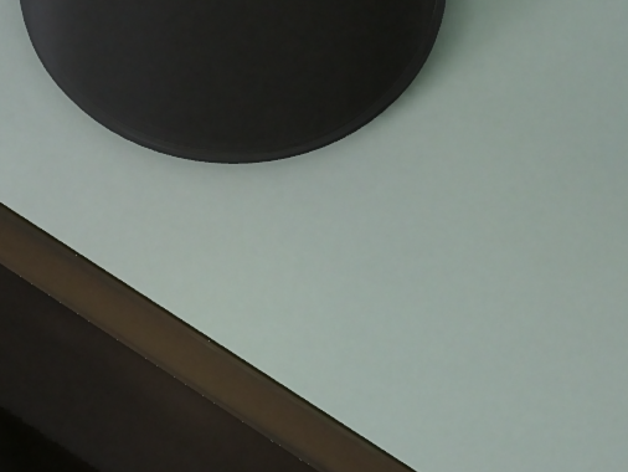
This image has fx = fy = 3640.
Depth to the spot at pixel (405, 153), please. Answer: 65.0 cm
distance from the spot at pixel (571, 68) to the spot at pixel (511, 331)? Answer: 5.7 cm
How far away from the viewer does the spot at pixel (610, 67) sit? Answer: 66.1 cm
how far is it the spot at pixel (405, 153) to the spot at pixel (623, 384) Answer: 6.0 cm
